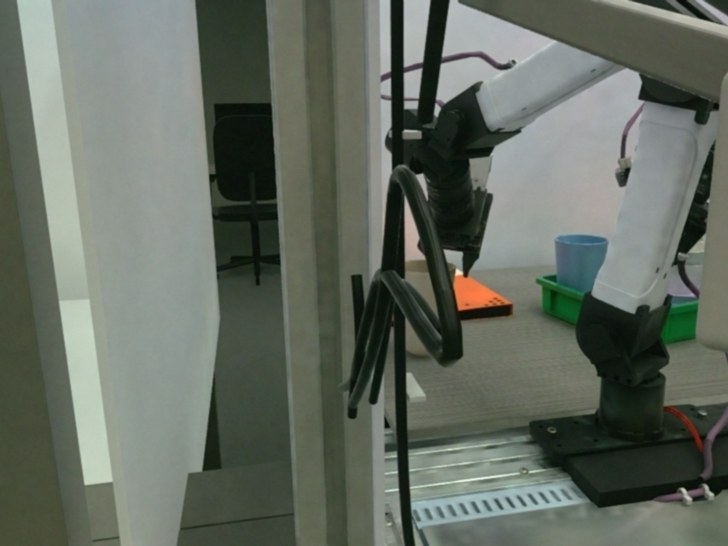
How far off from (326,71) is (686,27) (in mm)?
162

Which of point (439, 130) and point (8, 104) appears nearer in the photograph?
point (8, 104)

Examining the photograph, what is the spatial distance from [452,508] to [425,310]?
451 millimetres

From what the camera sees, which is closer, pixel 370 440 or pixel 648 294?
pixel 370 440

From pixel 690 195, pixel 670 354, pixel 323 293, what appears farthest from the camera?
pixel 670 354

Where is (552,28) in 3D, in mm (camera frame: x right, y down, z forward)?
(65, -84, 221)

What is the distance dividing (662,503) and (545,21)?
50.2 cm

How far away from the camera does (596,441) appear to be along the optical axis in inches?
25.40

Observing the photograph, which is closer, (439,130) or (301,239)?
(301,239)

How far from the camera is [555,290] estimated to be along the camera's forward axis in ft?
3.506

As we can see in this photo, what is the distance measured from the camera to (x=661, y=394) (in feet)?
2.098

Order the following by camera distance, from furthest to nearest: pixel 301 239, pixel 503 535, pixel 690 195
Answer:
pixel 690 195 > pixel 503 535 > pixel 301 239

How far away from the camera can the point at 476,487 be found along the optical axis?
0.608 meters

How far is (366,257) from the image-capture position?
0.304 meters

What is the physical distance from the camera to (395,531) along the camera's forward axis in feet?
1.858

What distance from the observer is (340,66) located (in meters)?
0.282

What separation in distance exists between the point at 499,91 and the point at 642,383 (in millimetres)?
336

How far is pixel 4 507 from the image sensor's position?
305mm

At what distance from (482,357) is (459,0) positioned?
2.330 feet

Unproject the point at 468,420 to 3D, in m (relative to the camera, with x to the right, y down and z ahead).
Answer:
(0.120, 0.170, 0.742)

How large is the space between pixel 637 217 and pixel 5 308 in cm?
52.7

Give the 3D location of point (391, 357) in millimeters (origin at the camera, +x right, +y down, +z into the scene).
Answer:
(40, 123, 939)

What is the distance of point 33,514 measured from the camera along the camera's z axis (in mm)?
308
